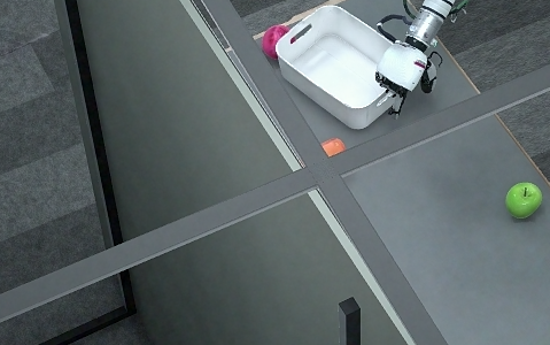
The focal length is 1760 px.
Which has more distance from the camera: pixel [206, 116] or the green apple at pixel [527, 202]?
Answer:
green apple at pixel [527, 202]
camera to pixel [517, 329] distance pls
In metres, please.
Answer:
3.67
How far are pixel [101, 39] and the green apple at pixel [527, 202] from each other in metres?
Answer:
0.97
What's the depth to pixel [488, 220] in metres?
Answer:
3.83
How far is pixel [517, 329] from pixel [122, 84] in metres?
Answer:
0.96
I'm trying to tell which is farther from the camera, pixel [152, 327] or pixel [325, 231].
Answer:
pixel [152, 327]
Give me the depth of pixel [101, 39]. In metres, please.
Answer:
3.58
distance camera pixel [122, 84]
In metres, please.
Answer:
3.57
